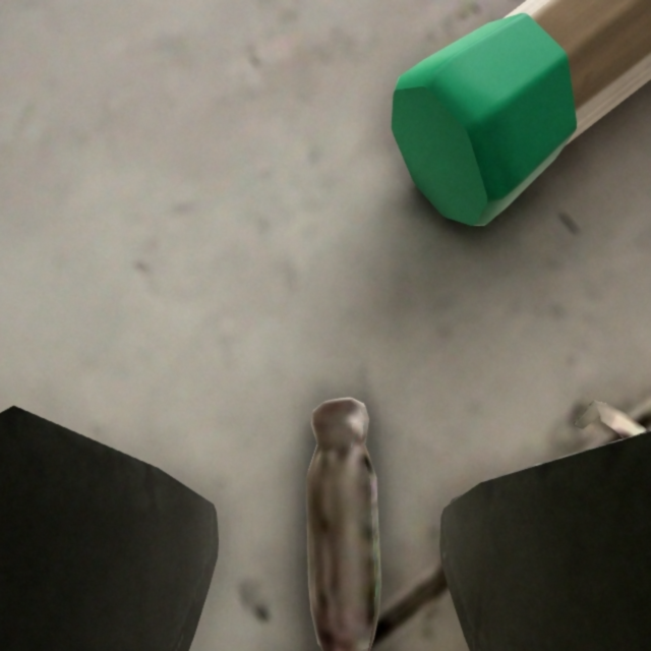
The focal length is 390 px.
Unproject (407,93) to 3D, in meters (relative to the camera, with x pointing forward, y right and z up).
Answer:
(0.064, 0.014, 0.039)

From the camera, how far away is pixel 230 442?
3.26 inches

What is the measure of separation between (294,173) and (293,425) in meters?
0.06

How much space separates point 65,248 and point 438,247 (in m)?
0.08

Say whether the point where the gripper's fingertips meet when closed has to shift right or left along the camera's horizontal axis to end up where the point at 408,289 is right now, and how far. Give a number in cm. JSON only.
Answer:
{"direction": "right", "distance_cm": 1.8}

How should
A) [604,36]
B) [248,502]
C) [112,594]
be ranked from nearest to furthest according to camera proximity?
[112,594] < [604,36] < [248,502]

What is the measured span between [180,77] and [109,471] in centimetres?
8.6

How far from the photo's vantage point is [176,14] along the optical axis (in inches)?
3.46

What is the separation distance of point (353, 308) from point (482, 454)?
1.62 inches

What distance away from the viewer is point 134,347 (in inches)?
3.32

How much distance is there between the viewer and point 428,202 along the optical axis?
8.5 cm

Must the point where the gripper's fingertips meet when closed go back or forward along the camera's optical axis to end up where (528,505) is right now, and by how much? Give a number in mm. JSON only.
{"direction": "back", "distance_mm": 31}

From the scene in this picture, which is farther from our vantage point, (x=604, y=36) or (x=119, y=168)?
(x=119, y=168)

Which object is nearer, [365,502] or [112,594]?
[112,594]

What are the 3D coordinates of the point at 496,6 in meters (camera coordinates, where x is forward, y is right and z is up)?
(0.087, 0.038, 0.071)

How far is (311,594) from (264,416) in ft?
0.11

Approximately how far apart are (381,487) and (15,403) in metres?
0.08

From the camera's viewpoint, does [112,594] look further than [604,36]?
No

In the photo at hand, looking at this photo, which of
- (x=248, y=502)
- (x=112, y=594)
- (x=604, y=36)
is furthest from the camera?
(x=248, y=502)

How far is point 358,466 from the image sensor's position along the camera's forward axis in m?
0.07

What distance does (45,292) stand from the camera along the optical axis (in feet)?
0.28

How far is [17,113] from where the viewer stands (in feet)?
0.29

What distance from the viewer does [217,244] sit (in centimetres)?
8.5

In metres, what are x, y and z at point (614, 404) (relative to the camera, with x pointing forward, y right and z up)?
(0.082, 0.061, -0.017)

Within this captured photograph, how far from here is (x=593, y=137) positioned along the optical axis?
85 mm

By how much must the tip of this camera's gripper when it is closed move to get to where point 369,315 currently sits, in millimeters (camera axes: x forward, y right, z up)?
(14, 10, 32)

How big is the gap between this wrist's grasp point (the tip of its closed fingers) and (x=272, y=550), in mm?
23
